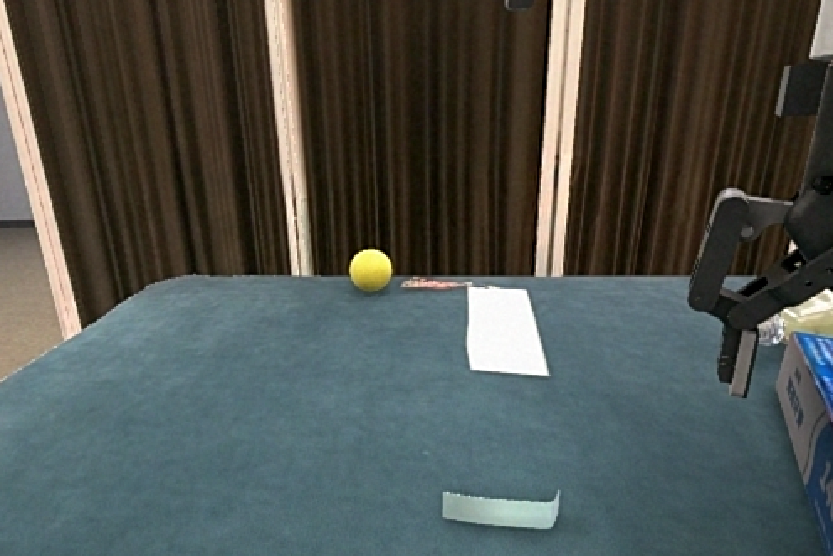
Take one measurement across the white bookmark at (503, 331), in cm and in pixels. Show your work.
Actual size ~ 6.9 cm
Edge pixels: (467, 331), (537, 331)
Apparent size = 537 - 467 = 70 px
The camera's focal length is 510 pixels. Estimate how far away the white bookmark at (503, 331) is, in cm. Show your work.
Depth = focal length * actual size / apparent size = 510 * 6.9 / 70 = 50.3 cm
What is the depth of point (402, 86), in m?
1.068
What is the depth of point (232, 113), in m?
1.117
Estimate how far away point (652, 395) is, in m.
0.395
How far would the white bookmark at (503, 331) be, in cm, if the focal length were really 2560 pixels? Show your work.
Depth = focal length * actual size / apparent size = 2560 * 6.9 / 70 = 252.3 cm
